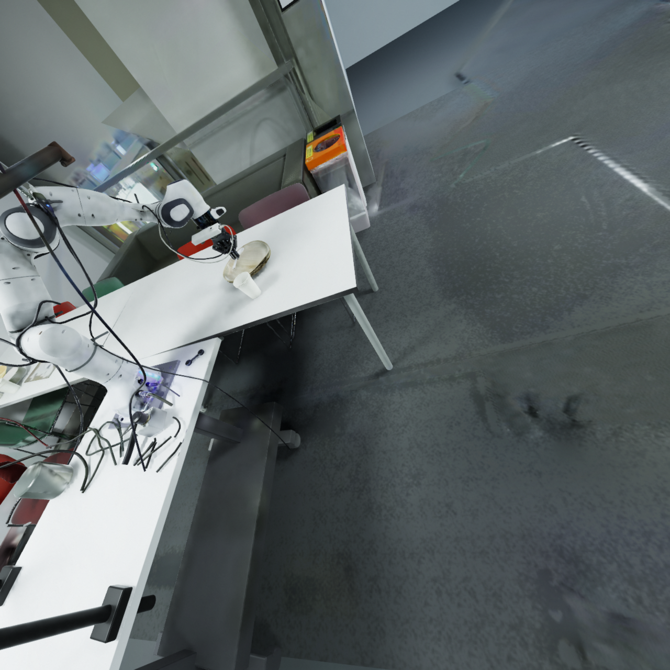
Q: The spot at (347, 655) — depth (m)?
A: 1.00
Q: I need to know which is nearer the camera, the spot at (328, 96) or the spot at (391, 365).
A: spot at (391, 365)
Q: Can you tell how far the spot at (246, 554) is from the camera (m)?
A: 1.12
Q: how far is the spot at (347, 655) from the spot at (435, 302) in real life
(Unit: m)
A: 1.63
Q: Which of the spot at (435, 302) and the spot at (556, 386) is at the front, depth-wise?
A: spot at (556, 386)
